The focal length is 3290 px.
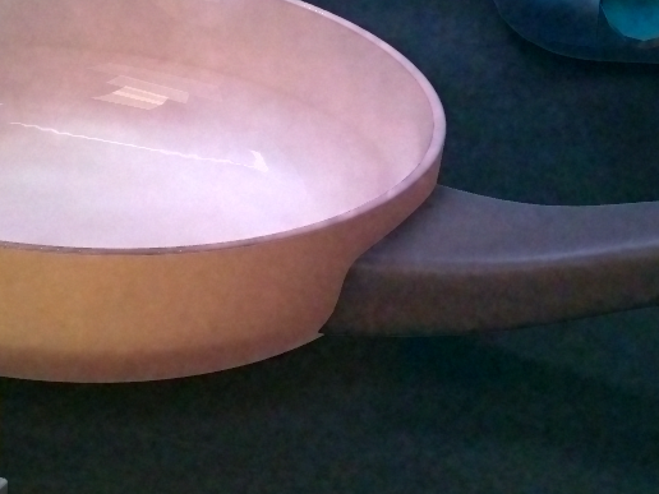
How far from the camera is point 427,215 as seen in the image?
0.484 m

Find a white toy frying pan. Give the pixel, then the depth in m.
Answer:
(30,230), 0.521 m

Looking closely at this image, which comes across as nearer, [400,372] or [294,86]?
[400,372]

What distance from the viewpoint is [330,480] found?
0.460m

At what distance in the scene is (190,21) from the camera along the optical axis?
55.2cm

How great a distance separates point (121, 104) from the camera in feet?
1.818

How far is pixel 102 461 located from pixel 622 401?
8.0 cm

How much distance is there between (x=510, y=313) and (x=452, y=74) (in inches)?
5.60

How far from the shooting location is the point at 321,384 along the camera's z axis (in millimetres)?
487

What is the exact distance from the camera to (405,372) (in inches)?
19.39

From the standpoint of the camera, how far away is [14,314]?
453 mm

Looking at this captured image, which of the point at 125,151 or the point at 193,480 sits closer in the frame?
the point at 193,480

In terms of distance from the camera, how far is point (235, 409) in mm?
478

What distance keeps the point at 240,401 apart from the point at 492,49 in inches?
6.27

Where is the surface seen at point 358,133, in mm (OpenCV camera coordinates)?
(5, -18, 534)

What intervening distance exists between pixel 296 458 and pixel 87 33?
0.117 meters

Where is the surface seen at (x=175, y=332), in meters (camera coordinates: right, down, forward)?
(-0.021, 0.012, 0.459)
